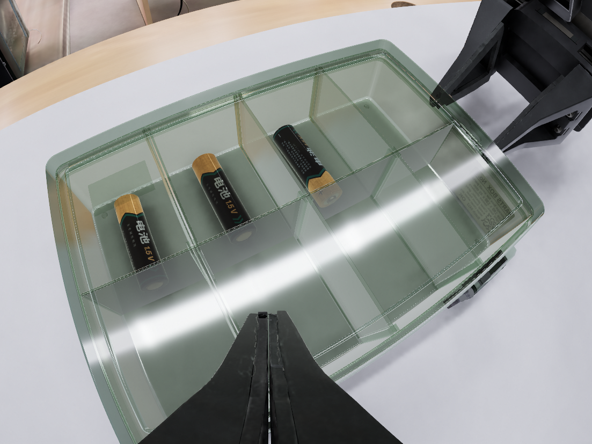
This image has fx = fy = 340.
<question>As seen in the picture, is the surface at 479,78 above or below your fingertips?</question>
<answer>Above</answer>
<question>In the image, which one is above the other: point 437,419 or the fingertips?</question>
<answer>The fingertips</answer>
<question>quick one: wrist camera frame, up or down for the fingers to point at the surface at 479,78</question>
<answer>up</answer>
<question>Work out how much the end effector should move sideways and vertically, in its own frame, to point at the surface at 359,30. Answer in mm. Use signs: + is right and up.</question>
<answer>+81, +97</answer>
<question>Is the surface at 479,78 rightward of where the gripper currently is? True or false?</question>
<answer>True</answer>
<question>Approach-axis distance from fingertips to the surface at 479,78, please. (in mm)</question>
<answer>130</answer>
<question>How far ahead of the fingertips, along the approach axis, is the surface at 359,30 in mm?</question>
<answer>232</answer>
